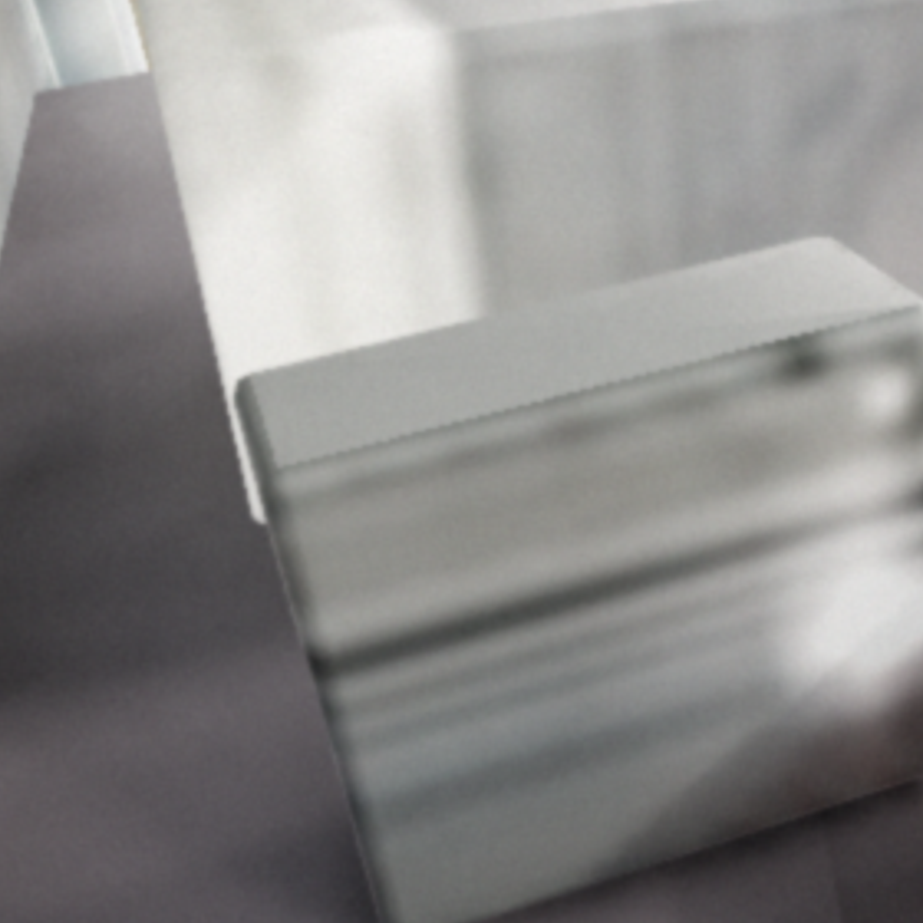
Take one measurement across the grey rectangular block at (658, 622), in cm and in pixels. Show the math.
Real span ≈ 8.3 cm
Edges: (566, 296), (721, 841)
Span in the image = sqrt((721 - 566)^2 + (841 - 296)^2) = 567 px
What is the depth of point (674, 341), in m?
0.192
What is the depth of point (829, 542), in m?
0.203
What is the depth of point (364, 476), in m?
0.176
